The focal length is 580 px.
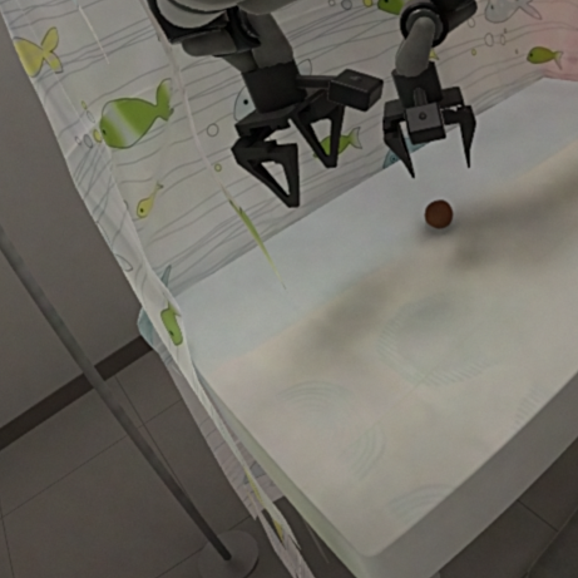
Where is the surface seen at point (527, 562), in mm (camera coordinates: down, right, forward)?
(554, 514, 1041)

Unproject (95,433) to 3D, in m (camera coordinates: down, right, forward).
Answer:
(0.500, -0.673, 1.884)

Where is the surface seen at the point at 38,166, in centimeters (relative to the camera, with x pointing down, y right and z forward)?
(-42.9, -83.1, 178.0)

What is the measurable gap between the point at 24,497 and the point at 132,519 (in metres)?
0.506

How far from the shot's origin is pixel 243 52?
537 mm

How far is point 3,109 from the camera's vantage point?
1.659 m

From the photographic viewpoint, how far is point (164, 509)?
4.902 feet

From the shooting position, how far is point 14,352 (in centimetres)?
192.3

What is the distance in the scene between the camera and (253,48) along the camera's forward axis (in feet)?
1.678

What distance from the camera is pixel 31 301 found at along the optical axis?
1.906 metres

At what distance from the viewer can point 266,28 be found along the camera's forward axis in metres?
0.496

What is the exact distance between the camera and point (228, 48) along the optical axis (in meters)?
0.497

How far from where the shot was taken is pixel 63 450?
1.860m
